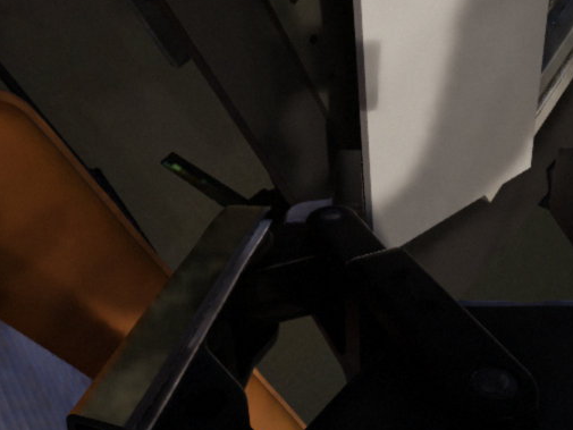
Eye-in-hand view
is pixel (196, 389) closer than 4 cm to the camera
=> No
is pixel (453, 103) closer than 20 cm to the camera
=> No
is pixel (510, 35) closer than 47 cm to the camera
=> Yes
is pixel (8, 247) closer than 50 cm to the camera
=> Yes
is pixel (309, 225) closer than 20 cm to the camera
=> Yes
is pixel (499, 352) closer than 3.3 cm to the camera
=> No
